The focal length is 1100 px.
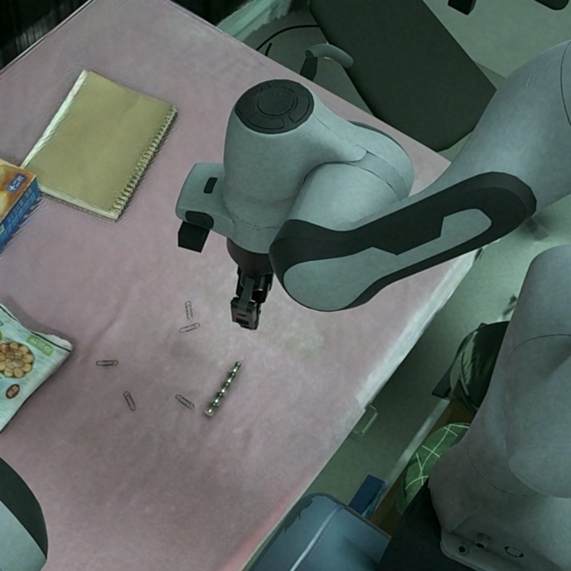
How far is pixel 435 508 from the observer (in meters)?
1.297

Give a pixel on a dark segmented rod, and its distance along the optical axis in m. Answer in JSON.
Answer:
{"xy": [214, 404], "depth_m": 1.364}

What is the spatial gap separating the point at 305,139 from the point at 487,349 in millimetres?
1143

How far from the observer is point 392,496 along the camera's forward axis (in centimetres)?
185.2

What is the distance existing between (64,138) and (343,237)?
759 mm

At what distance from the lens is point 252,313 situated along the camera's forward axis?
1.155 m

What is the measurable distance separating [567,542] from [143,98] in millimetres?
865

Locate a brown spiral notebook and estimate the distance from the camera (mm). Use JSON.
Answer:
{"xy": [97, 136], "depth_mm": 1575}

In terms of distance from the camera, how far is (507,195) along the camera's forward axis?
0.840m

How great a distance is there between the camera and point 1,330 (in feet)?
4.466

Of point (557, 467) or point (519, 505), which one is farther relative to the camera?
point (519, 505)

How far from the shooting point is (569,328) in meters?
1.000

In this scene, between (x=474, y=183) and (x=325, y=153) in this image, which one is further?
(x=325, y=153)

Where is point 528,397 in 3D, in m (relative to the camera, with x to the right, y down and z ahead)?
(0.216, 0.100, 0.979)

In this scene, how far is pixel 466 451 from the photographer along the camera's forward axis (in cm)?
120.3

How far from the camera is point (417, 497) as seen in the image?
4.381ft

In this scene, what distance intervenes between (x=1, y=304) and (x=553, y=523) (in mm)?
723

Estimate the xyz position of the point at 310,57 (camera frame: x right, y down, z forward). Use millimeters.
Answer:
(42, -378, 1824)

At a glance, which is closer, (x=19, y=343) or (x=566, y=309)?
(x=566, y=309)
